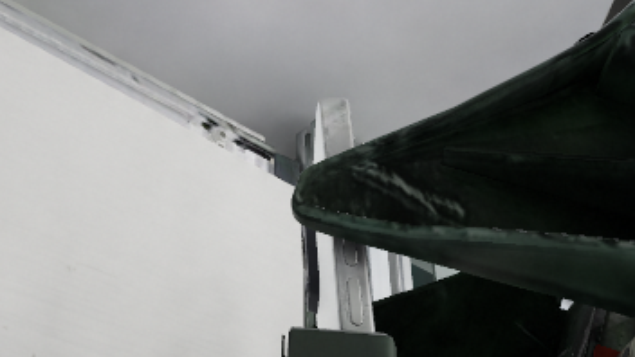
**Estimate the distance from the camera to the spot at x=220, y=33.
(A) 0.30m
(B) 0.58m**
(B) 0.58m

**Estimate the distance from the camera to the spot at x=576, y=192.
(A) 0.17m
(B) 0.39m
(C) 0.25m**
(A) 0.17m

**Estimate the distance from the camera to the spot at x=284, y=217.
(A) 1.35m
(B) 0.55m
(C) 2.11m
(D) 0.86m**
(B) 0.55m

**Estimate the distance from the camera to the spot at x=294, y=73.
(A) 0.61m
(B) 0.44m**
(A) 0.61m

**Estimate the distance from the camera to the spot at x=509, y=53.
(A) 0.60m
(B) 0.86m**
(A) 0.60m

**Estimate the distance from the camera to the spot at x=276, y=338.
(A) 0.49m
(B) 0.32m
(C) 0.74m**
(A) 0.49m

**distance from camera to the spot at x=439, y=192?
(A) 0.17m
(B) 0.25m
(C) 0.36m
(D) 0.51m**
(A) 0.17m

